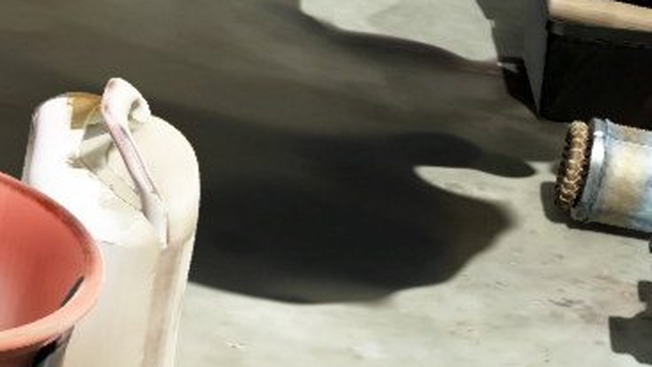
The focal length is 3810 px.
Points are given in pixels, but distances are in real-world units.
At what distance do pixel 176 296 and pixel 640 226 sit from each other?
73.0 centimetres

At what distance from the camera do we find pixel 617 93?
139.94 inches

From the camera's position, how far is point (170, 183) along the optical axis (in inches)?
106.66

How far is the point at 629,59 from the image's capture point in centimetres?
353.8

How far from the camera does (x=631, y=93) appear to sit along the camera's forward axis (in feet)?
11.66

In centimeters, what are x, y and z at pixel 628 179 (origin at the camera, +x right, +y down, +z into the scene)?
(26.4, -0.3, 331.9)

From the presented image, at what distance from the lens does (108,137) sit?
2732 millimetres

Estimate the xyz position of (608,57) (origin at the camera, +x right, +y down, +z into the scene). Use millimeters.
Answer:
(263, -117, 3536)

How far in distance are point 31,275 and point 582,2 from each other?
3.823ft

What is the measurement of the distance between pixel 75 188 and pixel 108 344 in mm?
114

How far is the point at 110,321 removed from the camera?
8.837 ft

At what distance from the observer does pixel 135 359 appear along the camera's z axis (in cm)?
271.5

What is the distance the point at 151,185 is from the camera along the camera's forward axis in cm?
266.7

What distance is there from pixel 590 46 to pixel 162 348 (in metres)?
0.91
